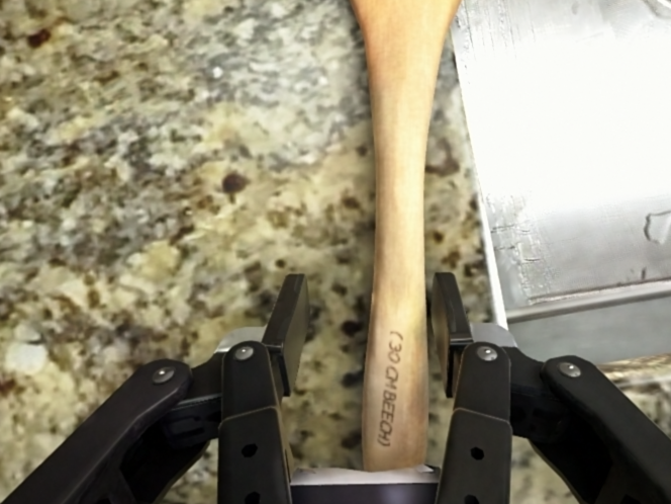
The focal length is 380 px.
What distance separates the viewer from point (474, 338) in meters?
0.107

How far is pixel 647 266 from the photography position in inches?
10.62

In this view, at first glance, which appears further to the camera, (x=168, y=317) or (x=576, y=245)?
(x=576, y=245)

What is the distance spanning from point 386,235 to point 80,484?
0.094 meters

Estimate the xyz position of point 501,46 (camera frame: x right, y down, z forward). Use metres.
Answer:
(0.138, -0.169, 0.294)

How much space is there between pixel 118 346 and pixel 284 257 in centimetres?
7.3

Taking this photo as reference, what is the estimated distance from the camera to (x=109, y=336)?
0.161 metres

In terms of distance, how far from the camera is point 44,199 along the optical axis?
0.165m

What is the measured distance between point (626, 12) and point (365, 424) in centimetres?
37.8

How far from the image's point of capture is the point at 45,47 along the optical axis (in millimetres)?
167

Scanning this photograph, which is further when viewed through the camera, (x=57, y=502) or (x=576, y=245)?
(x=576, y=245)

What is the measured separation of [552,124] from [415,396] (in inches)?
10.49

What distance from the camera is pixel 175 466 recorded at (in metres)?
0.103

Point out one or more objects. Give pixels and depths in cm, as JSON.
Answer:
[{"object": "wooden spatula", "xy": [412, 0], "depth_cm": 13.6}]

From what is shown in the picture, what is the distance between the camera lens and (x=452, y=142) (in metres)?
0.145

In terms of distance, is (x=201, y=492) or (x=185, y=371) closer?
(x=185, y=371)

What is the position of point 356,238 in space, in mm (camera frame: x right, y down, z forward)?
(9, -6, 149)

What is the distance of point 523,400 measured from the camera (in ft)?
0.299
